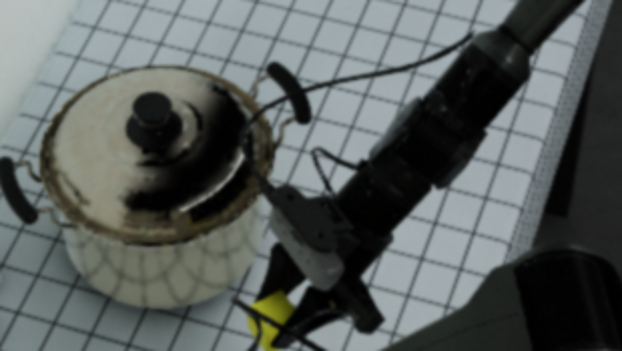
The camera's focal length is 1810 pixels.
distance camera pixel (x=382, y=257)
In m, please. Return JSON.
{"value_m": 1.76}

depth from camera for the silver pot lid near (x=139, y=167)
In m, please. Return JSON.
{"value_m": 1.63}

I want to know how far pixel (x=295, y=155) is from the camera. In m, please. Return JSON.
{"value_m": 1.84}

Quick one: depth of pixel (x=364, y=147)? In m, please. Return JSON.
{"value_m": 1.85}

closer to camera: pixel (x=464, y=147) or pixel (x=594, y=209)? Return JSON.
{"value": "pixel (x=464, y=147)"}

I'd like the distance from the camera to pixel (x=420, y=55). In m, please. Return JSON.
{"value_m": 1.93}

